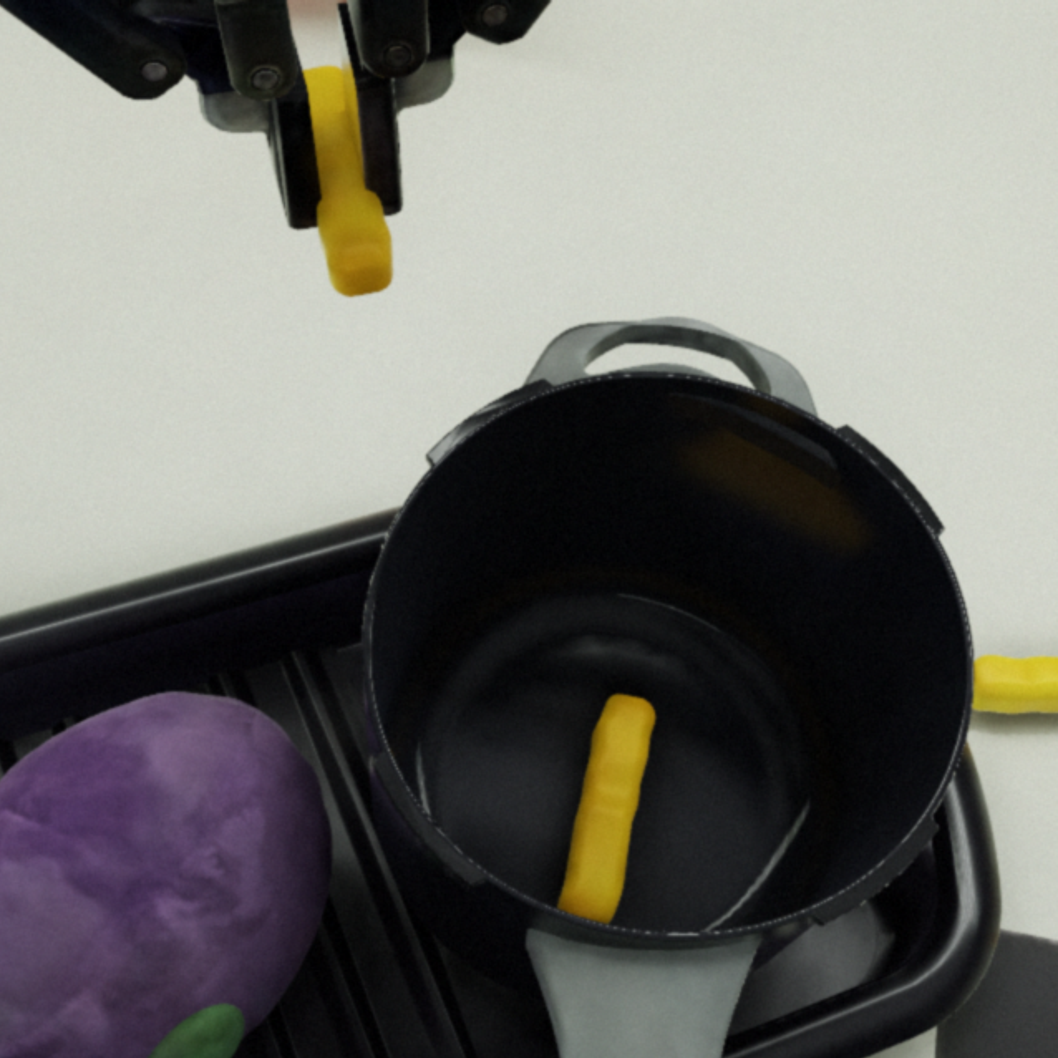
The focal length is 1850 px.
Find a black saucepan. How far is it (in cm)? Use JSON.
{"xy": [485, 611], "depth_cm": 42.5}
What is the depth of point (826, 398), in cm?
49.4
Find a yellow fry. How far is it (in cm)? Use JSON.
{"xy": [592, 823], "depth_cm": 39.9}
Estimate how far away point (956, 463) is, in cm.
49.0
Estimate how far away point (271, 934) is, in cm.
34.6
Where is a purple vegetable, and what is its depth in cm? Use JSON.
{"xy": [191, 833], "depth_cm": 33.5}
